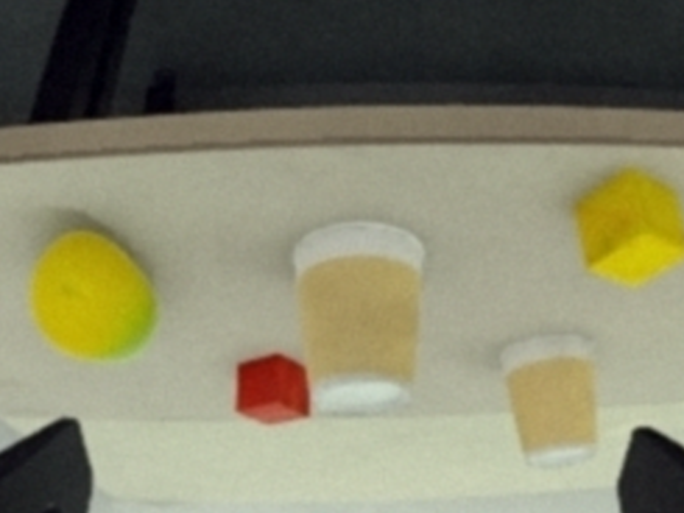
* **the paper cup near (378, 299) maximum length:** 102 millimetres
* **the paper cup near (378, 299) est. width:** 60 millimetres
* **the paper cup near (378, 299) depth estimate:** 356 millimetres
